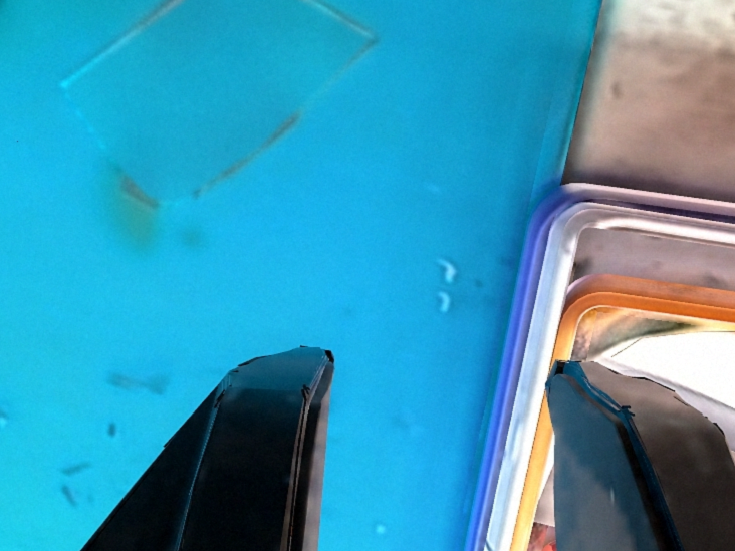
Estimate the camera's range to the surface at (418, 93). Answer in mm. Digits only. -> 141
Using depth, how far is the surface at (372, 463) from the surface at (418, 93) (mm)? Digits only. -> 56
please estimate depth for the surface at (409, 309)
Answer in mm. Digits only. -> 151
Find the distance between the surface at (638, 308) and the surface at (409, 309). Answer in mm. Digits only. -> 33
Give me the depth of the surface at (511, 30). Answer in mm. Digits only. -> 138
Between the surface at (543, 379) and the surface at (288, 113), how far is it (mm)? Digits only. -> 50
